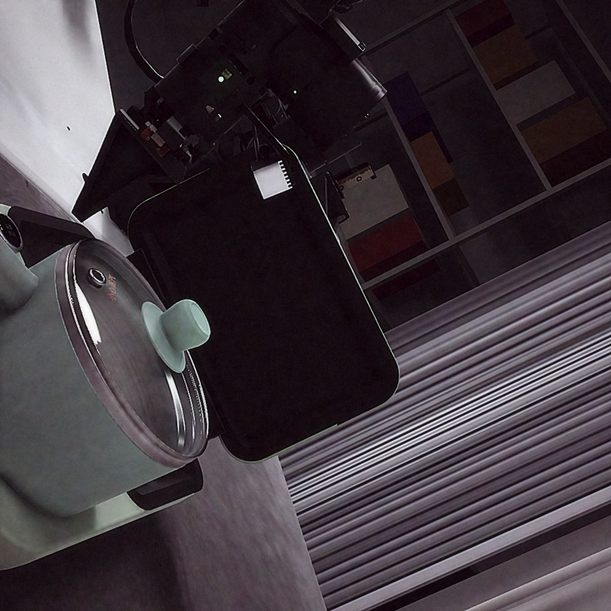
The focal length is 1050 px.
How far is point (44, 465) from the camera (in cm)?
61.5
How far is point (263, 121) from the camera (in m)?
0.766
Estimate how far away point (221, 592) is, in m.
0.992
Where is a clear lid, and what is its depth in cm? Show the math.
Location: (145, 350)
Opposite edges: (100, 239), (205, 449)
Apparent size = √((205 − 100)² + (449 − 239)²) = 235 px
Physical size ≈ 15.2 cm
Distance = focal length × physical size / apparent size = 1050 × 15.2 / 235 = 67.9 cm
